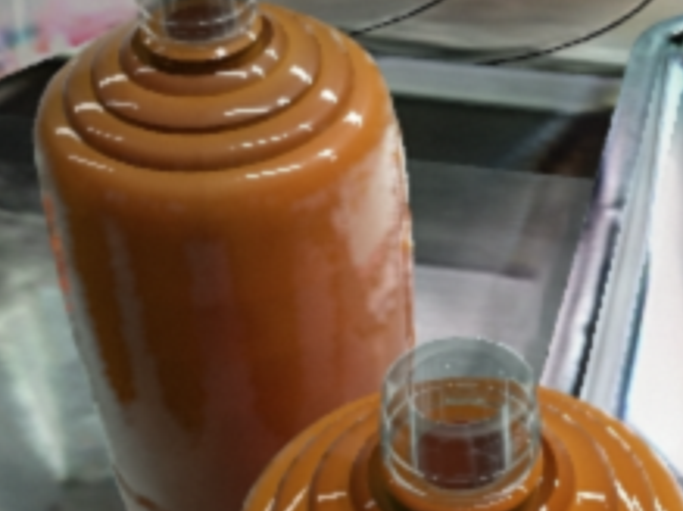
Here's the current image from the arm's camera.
Based on this photo, what's the distance between the surface at (644, 384) and the orange-brown bottle located at (157, 179), in centimetres?
Around 17 cm.
Could you tell me how far apart the surface at (247, 160) and the surface at (297, 478) really are, in centimetres?
Around 10 cm.
What's the range from the camera to the orange-brown bottle located at (157, 179), in centimetres?
Around 37 cm.
Is the surface at (350, 465) less than 20 cm out from the lens? (yes/no)
No.
Camera-to-surface at (297, 478) range, in centimetres?
Around 30 cm.
Could you work out the distance between the surface at (110, 172) and the surface at (575, 210), in centimetres?
Around 27 cm.
Does the surface at (575, 210) appear closer to the camera than the surface at (644, 384) in this picture? (yes/no)
No.
